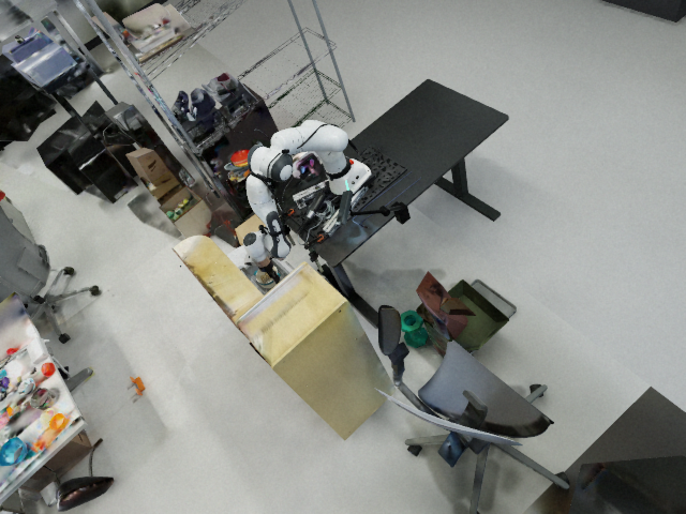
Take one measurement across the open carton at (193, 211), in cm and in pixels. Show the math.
True size ≈ 26.8 cm
Edges: (175, 226), (205, 202)
Apparent size = √((205 - 175)² + (226 - 202)²) = 38 px
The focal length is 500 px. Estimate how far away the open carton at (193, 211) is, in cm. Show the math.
Depth = focal length × true size / apparent size = 500 × 26.8 / 38 = 352.6 cm
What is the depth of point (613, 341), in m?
2.590
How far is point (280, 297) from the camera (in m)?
2.060
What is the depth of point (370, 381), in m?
2.480
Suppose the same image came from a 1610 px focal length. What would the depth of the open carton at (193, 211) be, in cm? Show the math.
Depth = focal length × true size / apparent size = 1610 × 26.8 / 38 = 1135.5 cm
